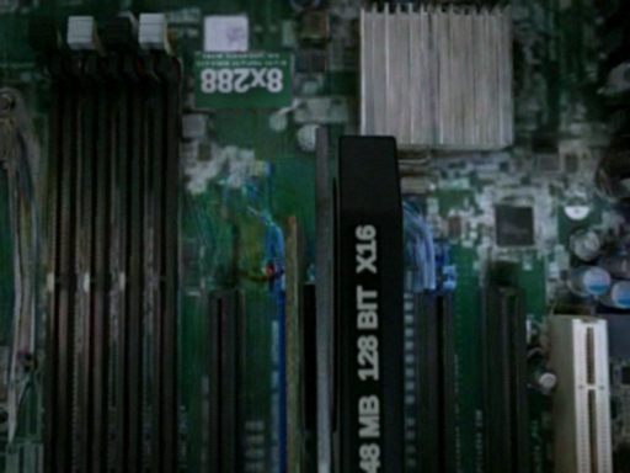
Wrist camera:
range the surface at column 15, row 249 to the gpu seen at column 366, row 313 - 12.3 centimetres.
range the surface at column 142, row 227 to the surface at column 135, row 144 - 2.4 centimetres.
range the surface at column 542, row 1 to the surface at column 580, row 356 - 10.8 centimetres.
range the surface at column 498, row 323 to the surface at column 53, row 159 - 13.7 centimetres.
